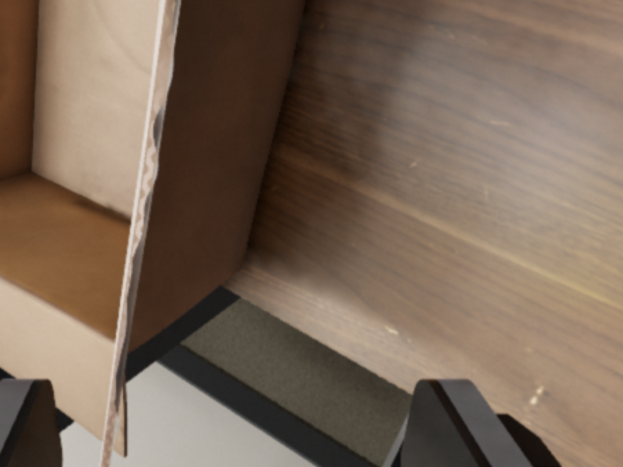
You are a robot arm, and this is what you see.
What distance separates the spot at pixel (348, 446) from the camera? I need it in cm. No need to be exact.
Roughly 151 cm.

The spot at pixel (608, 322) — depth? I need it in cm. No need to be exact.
Roughly 32 cm.

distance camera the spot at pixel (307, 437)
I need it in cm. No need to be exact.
Roughly 148 cm.

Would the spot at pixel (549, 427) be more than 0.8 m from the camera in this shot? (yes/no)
No.

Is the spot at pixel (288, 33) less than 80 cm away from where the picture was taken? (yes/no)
Yes.

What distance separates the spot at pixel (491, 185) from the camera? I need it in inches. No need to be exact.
Roughly 13 in.

